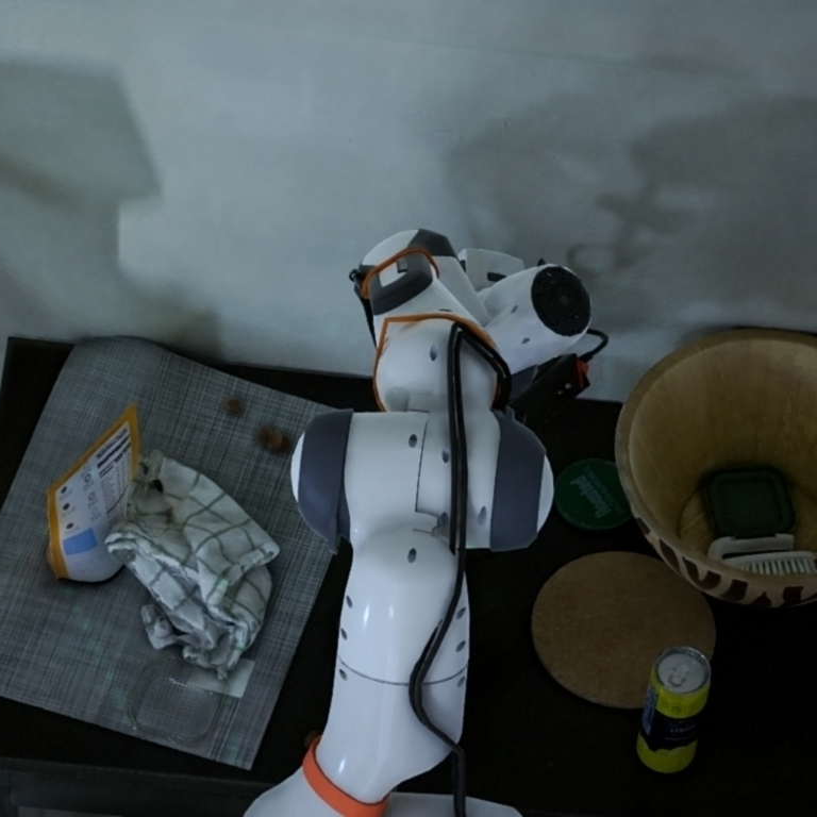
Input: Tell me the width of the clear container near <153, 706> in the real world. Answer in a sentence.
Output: In reality, the clear container near <153, 706> is 0.09 m wide.
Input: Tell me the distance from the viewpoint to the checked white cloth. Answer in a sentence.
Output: The photo places the checked white cloth at a depth of 4.32 m.
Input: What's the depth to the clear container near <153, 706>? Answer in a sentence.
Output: The camera depth at the clear container near <153, 706> is 4.29 m.
